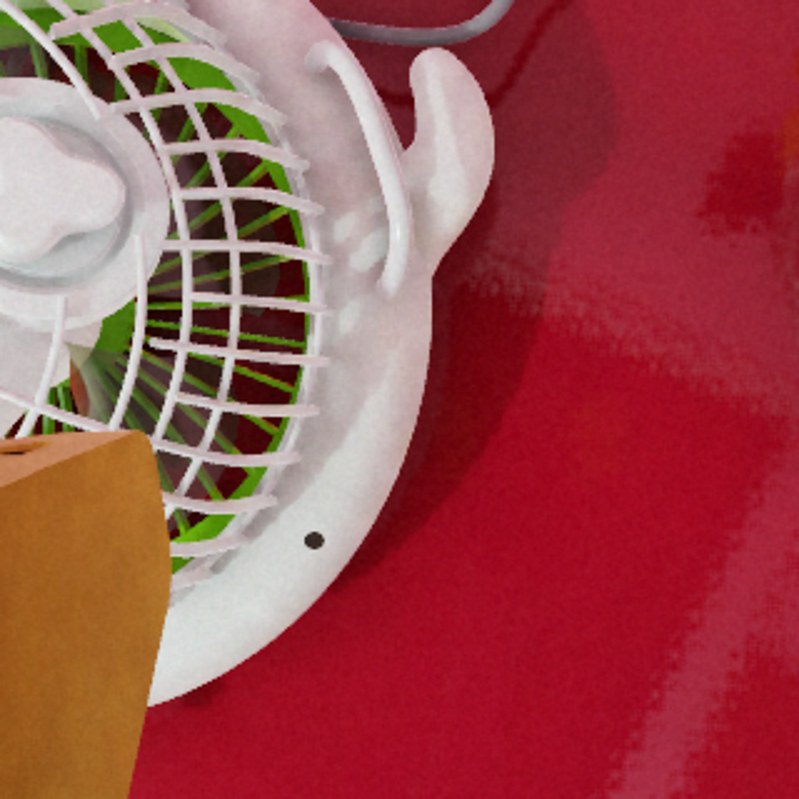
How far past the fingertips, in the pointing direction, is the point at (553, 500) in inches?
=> ~9.5 inches
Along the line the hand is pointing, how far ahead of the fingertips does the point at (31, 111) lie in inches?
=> ~6.6 inches
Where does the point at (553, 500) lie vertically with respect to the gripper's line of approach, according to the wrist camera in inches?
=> down 6.2 inches
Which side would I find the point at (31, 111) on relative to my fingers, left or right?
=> left
